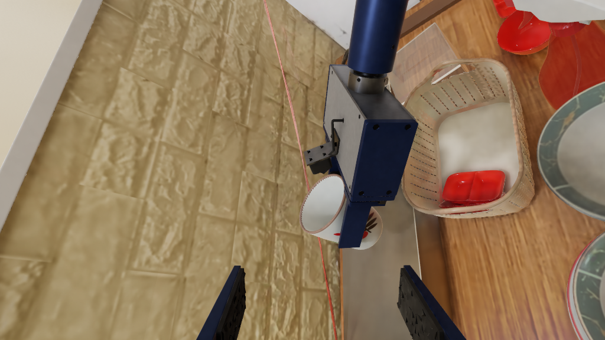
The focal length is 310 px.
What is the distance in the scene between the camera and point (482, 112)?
528 millimetres

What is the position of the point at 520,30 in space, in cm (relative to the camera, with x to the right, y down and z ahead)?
(36.6, -23.5, 51.9)

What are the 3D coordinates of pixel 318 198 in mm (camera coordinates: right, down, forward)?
(22, 40, 428)

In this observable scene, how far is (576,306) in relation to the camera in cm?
30.7

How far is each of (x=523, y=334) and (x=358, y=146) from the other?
1.194 feet

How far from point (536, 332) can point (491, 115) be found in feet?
1.056

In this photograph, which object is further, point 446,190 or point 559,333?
point 446,190

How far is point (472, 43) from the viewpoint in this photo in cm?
58.6

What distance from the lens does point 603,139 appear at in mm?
391

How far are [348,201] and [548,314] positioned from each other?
1.041 ft

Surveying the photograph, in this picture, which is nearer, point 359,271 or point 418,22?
point 359,271

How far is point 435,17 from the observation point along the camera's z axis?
671 mm

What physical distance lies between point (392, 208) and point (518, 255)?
180 mm

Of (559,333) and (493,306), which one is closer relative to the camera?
(559,333)

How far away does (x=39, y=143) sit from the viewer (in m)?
0.365

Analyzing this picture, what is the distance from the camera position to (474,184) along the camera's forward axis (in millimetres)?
483

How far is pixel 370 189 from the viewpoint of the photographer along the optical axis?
28.3cm
